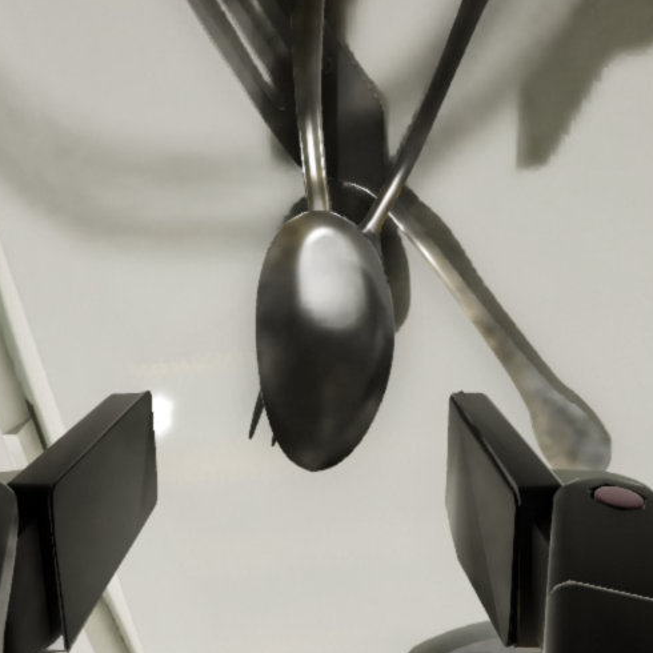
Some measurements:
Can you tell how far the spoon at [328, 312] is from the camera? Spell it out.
Sixteen centimetres.

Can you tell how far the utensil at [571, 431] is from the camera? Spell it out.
Eighteen centimetres.

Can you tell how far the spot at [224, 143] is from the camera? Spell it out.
Fifteen centimetres.

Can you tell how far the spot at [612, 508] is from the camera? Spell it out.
Six centimetres.

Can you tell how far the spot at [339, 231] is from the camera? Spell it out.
Fifteen centimetres.

